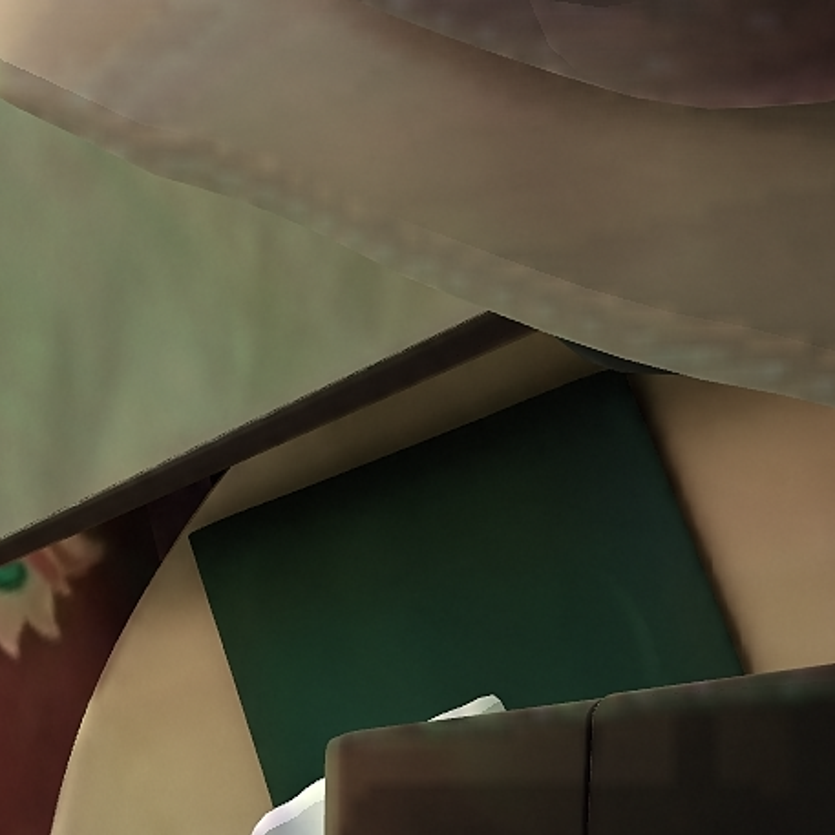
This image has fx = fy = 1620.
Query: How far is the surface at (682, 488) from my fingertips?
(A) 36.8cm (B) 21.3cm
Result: (A)
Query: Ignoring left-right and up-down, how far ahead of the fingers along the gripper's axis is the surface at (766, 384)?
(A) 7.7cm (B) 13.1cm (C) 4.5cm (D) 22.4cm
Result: (C)
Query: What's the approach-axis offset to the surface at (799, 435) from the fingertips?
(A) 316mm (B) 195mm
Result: (A)
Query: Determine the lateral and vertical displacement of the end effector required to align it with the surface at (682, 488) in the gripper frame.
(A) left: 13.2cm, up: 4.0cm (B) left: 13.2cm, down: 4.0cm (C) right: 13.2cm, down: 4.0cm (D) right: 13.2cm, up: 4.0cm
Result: (C)
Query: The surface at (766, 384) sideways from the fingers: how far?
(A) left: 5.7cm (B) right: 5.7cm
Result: (B)
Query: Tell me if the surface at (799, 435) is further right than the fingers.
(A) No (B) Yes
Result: (B)
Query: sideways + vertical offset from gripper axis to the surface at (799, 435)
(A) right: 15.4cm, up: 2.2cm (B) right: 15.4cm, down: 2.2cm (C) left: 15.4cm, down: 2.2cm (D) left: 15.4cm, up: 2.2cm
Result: (B)
